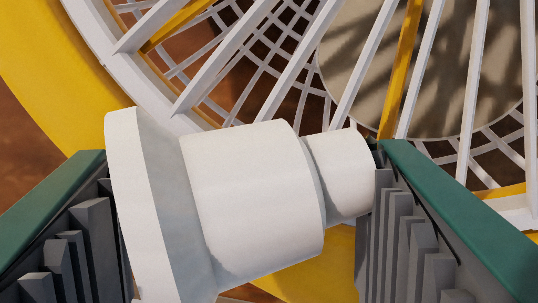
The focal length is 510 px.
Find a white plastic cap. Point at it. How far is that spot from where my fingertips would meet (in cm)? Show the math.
Where the fingertips would meet: at (246, 221), depth ≈ 7.9 cm
White plastic cap: at (271, 184), depth ≈ 5.9 cm
Ahead = object depth − fingertip depth = 5.9 − 7.9 = -2.0 cm
Right of the fingertips ≈ 0.4 cm
Down from the fingertips ≈ -0.7 cm
Straight-line distance = √(ahead² + right² + down²) = √((-2.0)² + 0.4² + (-0.7)²) = 2.2 cm
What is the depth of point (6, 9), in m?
0.106
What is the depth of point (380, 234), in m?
0.063
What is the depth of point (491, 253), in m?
0.044
